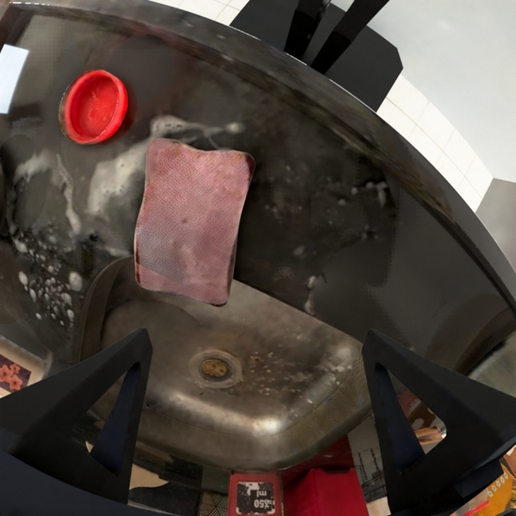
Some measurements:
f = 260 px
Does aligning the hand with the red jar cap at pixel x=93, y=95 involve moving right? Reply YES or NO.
NO.
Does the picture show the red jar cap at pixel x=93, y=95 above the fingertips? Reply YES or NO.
YES.
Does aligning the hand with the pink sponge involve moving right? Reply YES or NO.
NO.
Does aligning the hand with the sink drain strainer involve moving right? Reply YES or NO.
NO.
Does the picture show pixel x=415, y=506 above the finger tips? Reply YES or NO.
NO.
